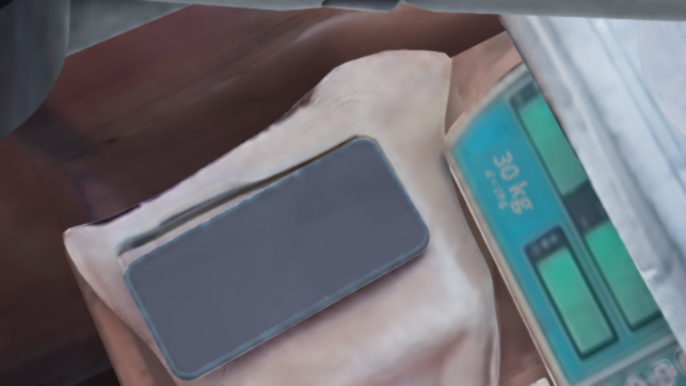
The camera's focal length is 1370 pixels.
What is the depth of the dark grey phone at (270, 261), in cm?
73.9
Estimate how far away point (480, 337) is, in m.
0.750
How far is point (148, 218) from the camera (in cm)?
76.5
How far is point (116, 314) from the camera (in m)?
0.778
